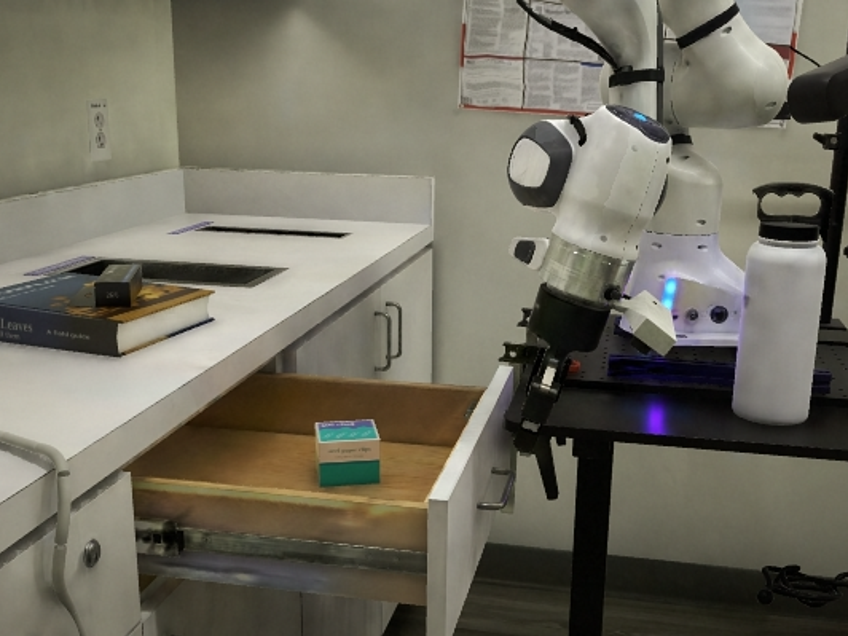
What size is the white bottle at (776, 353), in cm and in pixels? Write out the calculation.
True span ≈ 21.6 cm
Edges: (769, 424), (788, 240)
Span in the image = √((788 - 769)² + (424 - 240)²) = 185 px
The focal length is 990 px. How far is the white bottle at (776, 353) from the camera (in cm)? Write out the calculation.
Distance from the camera = focal length · true span / span in the image = 990 · 21.6 / 185 = 115.6 cm
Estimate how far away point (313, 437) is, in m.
1.328
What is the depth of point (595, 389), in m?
1.288
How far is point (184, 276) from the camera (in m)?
1.671
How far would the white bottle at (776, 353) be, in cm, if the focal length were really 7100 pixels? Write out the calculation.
Distance from the camera = focal length · true span / span in the image = 7100 · 21.6 / 185 = 829.0 cm
